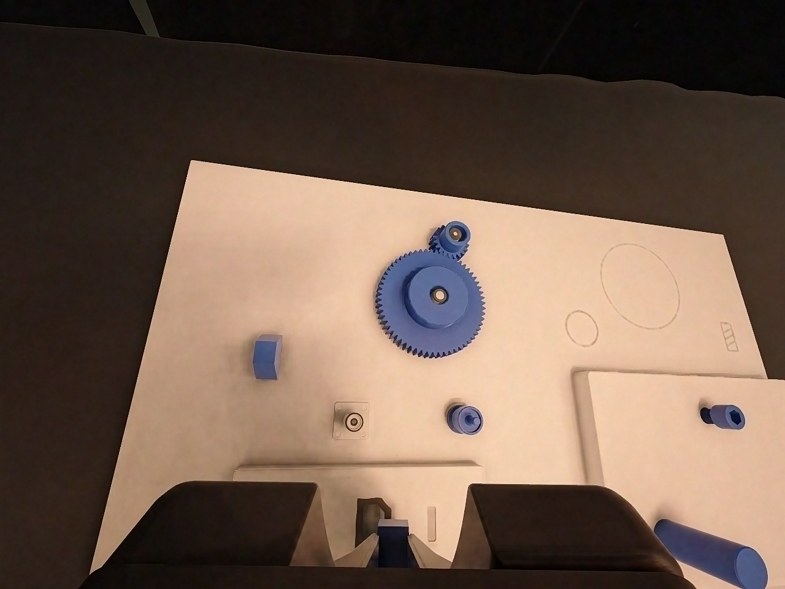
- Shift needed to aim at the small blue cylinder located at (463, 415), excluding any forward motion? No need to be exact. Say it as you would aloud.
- Four centimetres to the right, then three centimetres up
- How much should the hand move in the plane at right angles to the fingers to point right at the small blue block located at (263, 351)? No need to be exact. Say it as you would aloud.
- Six centimetres to the left, then seven centimetres up
